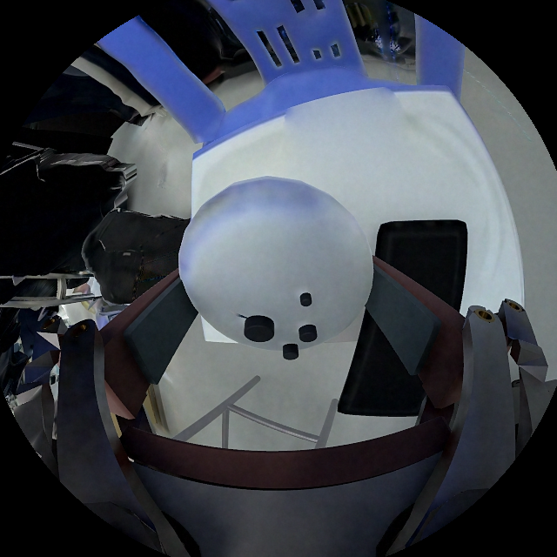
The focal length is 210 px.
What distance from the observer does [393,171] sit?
4.53 inches

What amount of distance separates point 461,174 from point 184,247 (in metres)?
0.180

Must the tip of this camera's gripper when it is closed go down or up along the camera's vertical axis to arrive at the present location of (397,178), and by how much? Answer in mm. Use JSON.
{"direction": "up", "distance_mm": 64}

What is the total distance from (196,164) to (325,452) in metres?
0.239

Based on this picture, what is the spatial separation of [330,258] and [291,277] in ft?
0.044

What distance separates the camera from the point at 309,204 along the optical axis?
0.053m

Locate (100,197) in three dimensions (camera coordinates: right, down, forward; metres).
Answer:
(-0.674, -0.305, 0.529)

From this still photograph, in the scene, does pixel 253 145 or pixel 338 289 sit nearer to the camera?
pixel 338 289

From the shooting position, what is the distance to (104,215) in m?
0.534

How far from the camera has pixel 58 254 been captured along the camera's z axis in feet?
1.327

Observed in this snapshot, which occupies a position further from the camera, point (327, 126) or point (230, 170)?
point (230, 170)

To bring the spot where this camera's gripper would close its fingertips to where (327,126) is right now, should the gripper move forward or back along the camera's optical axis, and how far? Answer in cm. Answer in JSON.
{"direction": "forward", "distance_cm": 2.3}

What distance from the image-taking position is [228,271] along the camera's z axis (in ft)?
0.209

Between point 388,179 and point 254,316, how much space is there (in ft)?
0.413

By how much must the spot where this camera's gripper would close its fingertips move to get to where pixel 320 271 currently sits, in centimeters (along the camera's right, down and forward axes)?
(1.2, 0.3, -4.4)

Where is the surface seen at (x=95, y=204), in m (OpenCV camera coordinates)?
(-0.698, -0.280, 0.526)

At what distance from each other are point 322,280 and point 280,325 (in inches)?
1.08

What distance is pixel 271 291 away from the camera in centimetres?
6.9

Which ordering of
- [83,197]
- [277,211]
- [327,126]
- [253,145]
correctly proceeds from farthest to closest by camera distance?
[83,197] > [253,145] > [327,126] > [277,211]

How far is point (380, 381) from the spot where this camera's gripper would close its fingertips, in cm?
9.9

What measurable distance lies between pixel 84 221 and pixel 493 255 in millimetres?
982

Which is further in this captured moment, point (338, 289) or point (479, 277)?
point (479, 277)

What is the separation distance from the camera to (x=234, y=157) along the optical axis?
166 mm

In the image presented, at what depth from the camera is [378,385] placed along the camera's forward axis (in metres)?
0.112

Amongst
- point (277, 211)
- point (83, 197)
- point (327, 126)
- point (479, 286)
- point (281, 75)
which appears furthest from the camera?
point (83, 197)

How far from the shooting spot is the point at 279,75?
21.8 centimetres

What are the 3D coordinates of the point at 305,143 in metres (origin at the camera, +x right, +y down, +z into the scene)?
(0.022, -0.109, 0.139)
